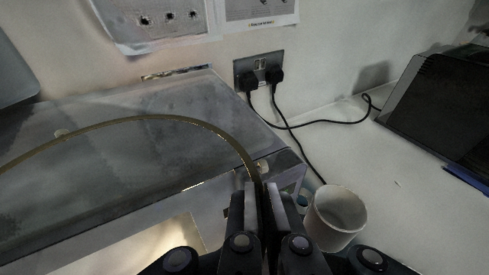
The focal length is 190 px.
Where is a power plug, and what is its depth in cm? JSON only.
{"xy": [251, 79], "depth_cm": 45.9}
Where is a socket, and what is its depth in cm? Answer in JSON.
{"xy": [245, 63], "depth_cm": 45.3}
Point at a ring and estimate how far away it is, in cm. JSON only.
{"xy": [250, 166], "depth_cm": 12.3}
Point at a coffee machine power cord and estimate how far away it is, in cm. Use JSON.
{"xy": [249, 102], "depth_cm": 51.0}
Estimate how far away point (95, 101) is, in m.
0.288
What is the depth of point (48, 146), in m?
0.140
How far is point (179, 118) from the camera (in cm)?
16.4
